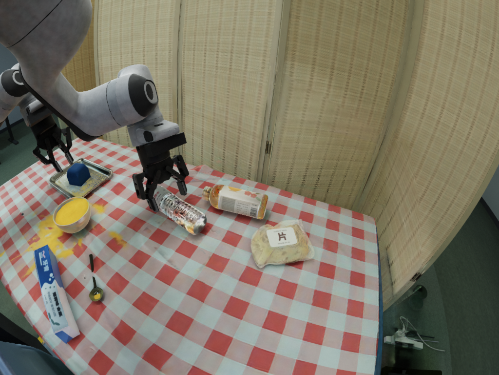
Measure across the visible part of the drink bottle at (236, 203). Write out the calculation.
Actual span ≈ 6.2 cm
Endpoints: (234, 212), (240, 189)
Span in pixels = √((240 − 234)² + (212 − 189)²) = 24 px
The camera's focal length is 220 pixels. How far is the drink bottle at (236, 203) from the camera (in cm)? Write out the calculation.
Depth = focal length × actual span ÷ span in pixels = 220 × 6.2 ÷ 24 = 56.8 cm
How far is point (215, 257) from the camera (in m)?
0.476
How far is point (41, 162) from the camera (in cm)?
69.2
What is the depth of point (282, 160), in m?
0.746
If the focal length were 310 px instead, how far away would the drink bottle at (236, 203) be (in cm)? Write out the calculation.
Depth = focal length × actual span ÷ span in pixels = 310 × 6.2 ÷ 24 = 80.1 cm
